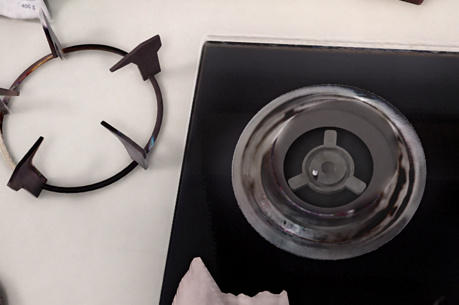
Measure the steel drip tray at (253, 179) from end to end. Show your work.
Actual size ≈ 21.5 cm
Opposite edges: (231, 172), (426, 172)
Size in the image = 426 - 231 = 195 px
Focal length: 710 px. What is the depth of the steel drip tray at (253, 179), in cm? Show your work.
Depth = focal length * actual size / size in the image = 710 * 21.5 / 195 = 78.3 cm
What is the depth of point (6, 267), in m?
0.772
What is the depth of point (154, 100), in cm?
84.5
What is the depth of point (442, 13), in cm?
87.1
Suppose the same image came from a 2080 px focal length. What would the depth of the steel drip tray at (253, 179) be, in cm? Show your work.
Depth = focal length * actual size / size in the image = 2080 * 21.5 / 195 = 229.3 cm
